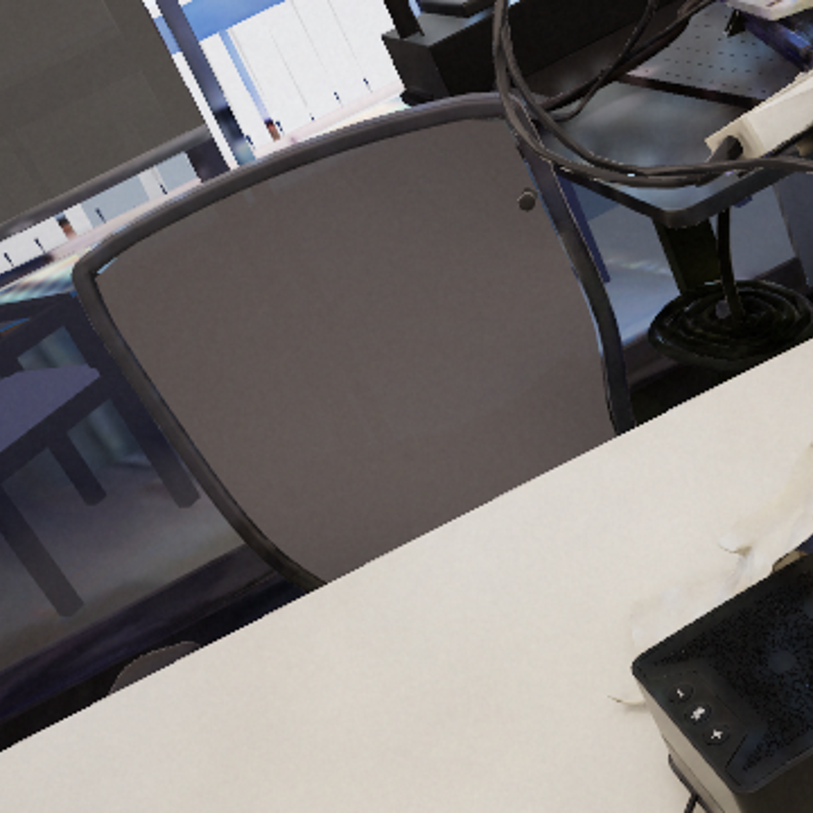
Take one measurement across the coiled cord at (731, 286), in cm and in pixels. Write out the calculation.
Physical size ≈ 11.6 cm
Edges: (715, 220), (742, 327)
Size in pixels = √((742 - 715)² + (327 - 220)²) = 110 px
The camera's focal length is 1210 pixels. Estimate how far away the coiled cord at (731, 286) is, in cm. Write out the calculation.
Depth = focal length · physical size / size in pixels = 1210 · 11.6 / 110 = 127.6 cm
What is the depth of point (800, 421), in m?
0.87
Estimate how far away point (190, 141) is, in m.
2.19
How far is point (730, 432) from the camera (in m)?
0.90
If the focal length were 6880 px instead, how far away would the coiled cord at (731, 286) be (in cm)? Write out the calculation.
Depth = focal length · physical size / size in pixels = 6880 · 11.6 / 110 = 725.5 cm
